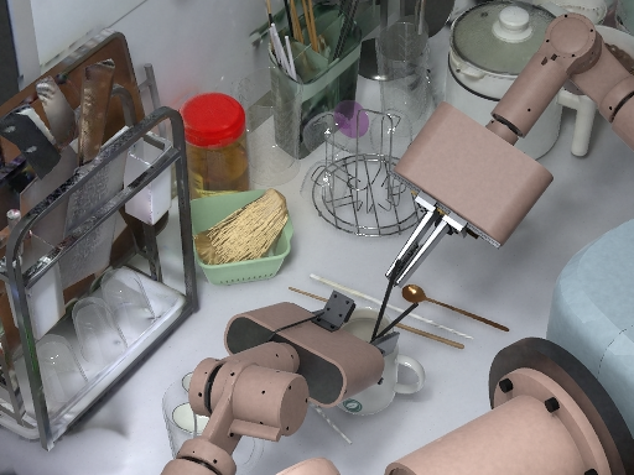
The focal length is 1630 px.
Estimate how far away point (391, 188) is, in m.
2.12
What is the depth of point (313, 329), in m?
1.75
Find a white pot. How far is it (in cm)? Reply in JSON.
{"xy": [492, 85], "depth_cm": 212.7}
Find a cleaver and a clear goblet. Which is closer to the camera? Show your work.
Cleaver: pixel (91, 121), depth ≈ 167.5 cm
Clear goblet: pixel (325, 187), depth ≈ 210.2 cm
Comparison: 167.5 < 210.2
Closer: cleaver
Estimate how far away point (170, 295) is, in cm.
203.3
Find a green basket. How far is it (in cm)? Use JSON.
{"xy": [261, 272], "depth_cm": 205.5}
